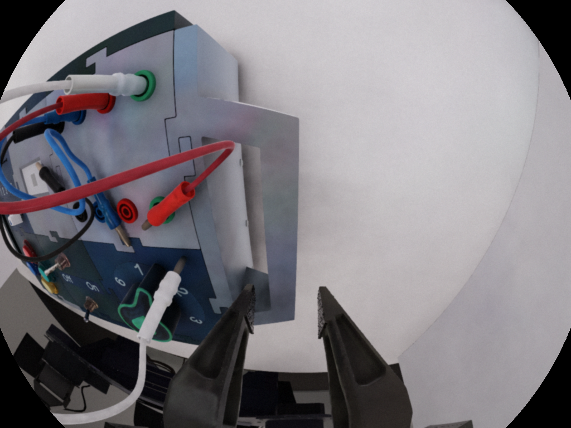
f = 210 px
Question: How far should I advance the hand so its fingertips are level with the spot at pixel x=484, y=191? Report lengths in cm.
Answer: 8.5 cm

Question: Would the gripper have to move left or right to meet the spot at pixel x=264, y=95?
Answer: Left

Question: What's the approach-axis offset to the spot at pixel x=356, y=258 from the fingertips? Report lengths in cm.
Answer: 7.2 cm

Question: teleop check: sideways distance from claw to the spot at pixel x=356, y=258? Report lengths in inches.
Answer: 2.8 in right

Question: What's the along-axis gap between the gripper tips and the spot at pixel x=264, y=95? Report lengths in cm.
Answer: 9.5 cm

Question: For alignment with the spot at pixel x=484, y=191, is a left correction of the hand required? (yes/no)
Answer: No

